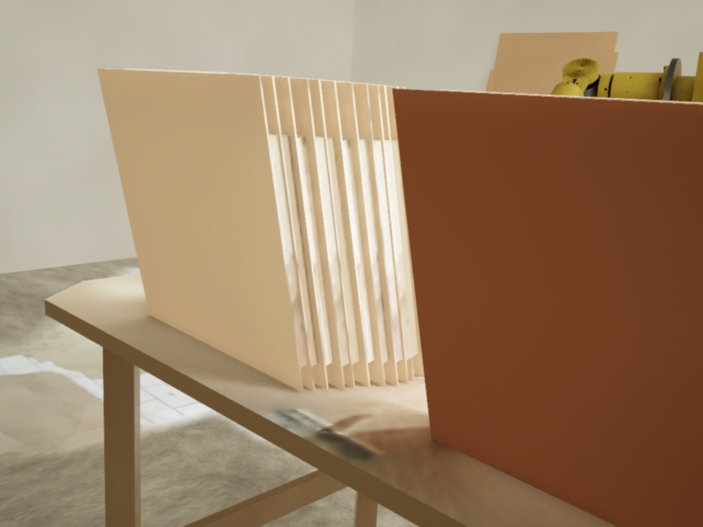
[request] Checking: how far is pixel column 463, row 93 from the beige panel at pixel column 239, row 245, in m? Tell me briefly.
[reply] Looks like 0.468 m.
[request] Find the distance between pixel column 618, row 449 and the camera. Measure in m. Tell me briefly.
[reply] Approximately 0.745 m.
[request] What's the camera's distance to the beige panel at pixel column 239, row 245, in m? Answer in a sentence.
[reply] The depth is 1.082 m.
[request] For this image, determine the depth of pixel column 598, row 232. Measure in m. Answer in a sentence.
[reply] I'd say 0.670 m.
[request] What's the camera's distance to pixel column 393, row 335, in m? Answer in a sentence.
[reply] Its depth is about 1.099 m.
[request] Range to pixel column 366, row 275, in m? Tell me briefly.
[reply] 1.065 m, roughly.
